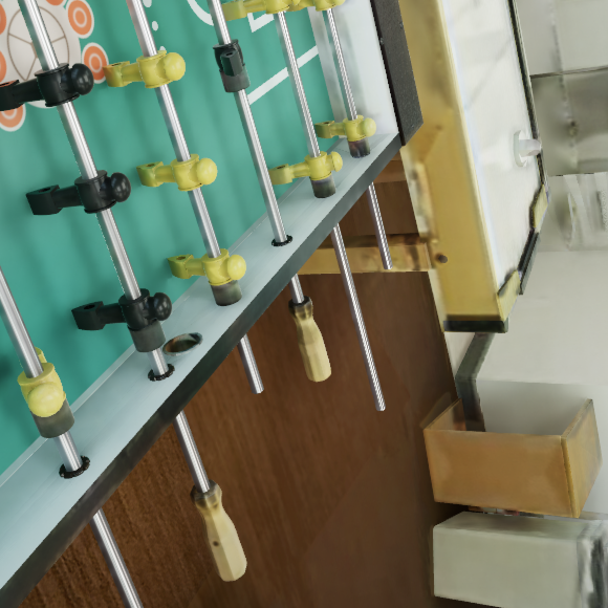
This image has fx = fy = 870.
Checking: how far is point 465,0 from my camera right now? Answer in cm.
204.4 cm
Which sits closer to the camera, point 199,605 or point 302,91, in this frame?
Point 302,91
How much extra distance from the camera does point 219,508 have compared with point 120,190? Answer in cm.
18.9 cm
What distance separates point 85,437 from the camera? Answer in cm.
85.2 cm
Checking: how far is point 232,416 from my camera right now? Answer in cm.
253.3 cm
